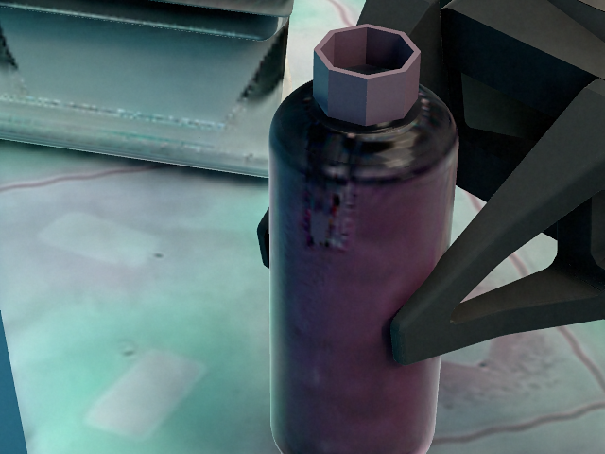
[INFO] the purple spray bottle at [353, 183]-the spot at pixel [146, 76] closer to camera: The purple spray bottle at [353, 183]
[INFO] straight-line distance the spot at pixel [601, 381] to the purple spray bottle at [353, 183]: 155 millimeters
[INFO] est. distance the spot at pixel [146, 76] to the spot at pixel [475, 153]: 151 millimeters
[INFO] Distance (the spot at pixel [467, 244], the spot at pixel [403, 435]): 57 millimeters
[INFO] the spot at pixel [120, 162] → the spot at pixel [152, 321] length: 89 millimeters
